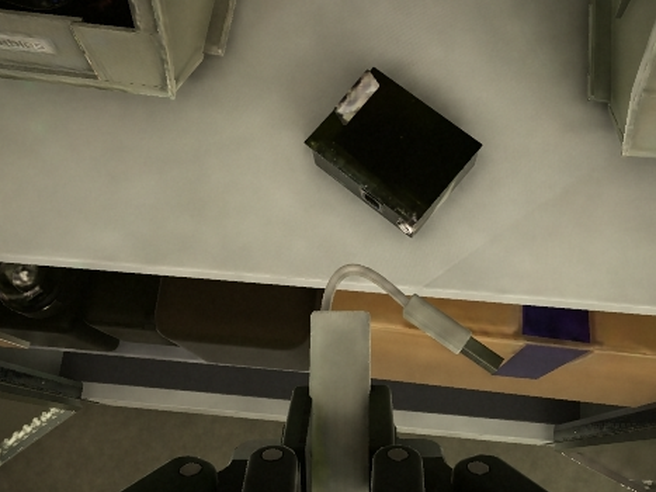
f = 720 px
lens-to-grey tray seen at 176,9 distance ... 0.404 m
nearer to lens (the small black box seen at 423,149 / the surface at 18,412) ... The small black box seen at 423,149
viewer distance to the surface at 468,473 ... 0.160 m
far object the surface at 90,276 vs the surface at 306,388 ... The surface at 90,276
